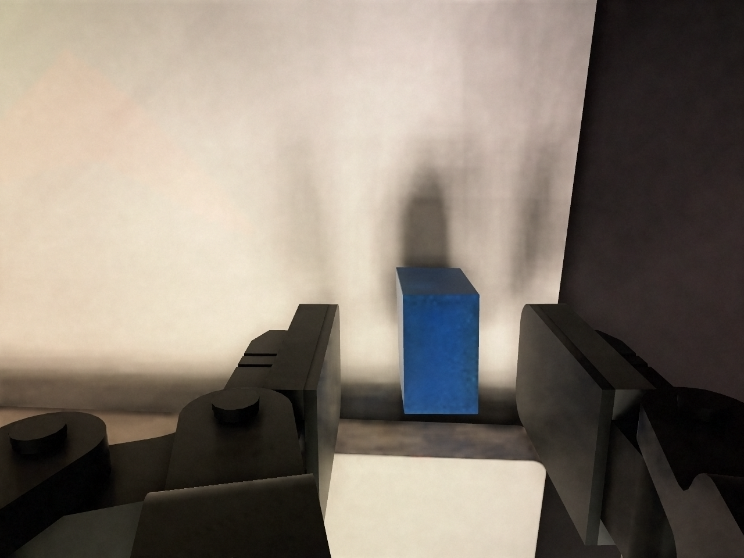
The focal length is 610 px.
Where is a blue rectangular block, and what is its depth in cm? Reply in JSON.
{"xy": [442, 311], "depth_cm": 9.8}
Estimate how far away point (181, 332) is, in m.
0.13
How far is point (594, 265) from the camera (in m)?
0.13
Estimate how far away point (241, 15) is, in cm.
11.0
